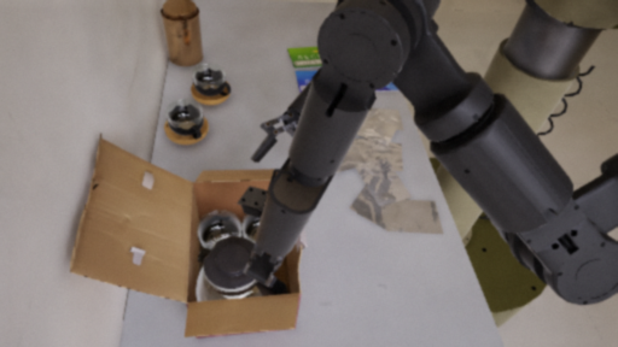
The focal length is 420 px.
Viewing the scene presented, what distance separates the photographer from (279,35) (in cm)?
120.5

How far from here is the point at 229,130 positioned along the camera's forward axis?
93.4cm

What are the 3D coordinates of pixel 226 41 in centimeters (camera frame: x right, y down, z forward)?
(-23.0, -36.8, 116.0)

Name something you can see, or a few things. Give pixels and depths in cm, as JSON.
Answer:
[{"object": "foil sachet", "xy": [380, 134], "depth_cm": 96.5}, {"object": "copper metal canister", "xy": [182, 43], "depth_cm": 101.9}, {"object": "glass cup", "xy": [182, 119], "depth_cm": 91.4}]

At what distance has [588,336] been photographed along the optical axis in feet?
4.808

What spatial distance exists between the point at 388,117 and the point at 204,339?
0.644 metres

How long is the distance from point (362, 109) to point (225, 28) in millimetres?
1027

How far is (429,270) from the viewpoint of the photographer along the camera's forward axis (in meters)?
0.751

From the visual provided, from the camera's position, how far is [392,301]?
0.705 metres

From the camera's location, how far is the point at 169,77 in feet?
3.396

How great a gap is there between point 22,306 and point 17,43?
0.775 feet

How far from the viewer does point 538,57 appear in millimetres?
761

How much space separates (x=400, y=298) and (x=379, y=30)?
56.4cm

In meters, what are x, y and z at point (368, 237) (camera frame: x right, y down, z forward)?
(0.112, 0.121, 0.784)

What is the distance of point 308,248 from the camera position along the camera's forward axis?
757 mm

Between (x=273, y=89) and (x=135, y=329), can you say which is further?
(x=273, y=89)

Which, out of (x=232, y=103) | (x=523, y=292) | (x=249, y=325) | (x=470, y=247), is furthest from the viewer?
(x=470, y=247)

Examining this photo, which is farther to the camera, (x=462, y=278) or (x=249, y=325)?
(x=462, y=278)
